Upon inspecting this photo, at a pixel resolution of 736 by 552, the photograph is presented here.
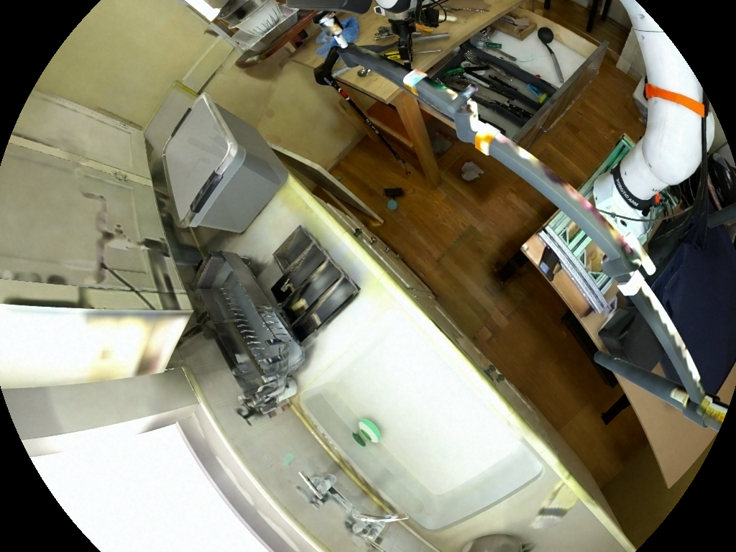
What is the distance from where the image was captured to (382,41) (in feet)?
2.29

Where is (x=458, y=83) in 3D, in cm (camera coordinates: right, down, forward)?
(33.7, -71.7, 76.6)

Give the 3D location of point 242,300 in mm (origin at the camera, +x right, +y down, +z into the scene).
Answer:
(-402, 77, 781)

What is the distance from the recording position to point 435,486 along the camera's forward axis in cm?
68.9

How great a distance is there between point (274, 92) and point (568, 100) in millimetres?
1274

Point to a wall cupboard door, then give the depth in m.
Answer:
[113,153], 0.475 m

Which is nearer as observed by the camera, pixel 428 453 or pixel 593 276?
pixel 593 276

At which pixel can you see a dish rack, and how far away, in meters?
(236, 295), 0.793 meters

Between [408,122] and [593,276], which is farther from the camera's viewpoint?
[408,122]

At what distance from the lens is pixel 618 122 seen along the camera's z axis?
1023 mm

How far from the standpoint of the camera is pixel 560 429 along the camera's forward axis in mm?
1086

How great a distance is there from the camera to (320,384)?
800 mm

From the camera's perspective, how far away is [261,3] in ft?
1.73

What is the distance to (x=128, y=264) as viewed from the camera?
34.6 centimetres

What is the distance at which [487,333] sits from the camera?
52.16 inches

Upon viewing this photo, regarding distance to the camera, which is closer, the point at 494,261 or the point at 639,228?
the point at 639,228

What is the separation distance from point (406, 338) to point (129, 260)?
0.74m

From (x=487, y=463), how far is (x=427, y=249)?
3.734 ft

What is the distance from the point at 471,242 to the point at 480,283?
0.23m

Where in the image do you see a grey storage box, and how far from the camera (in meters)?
(202, 169), 0.558 meters
